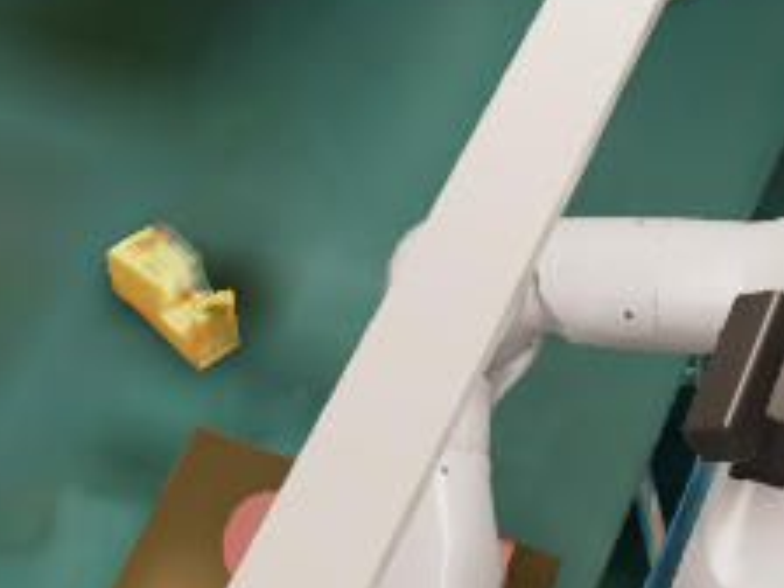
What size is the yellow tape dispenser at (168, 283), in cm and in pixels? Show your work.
Real size ≈ 14.9 cm
Edge pixels: (126, 241), (234, 349)
Apparent size = √((234 − 126)² + (349 − 241)²) = 153 px
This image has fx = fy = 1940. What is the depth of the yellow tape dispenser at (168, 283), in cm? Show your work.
Distance from the camera = focal length × real size / apparent size = 1940 × 14.9 / 153 = 188.9 cm
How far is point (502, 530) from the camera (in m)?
1.772
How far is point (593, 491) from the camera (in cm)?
179.6
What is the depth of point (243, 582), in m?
0.677
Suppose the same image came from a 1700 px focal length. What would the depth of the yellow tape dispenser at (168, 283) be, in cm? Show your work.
Distance from the camera = focal length × real size / apparent size = 1700 × 14.9 / 153 = 165.6 cm
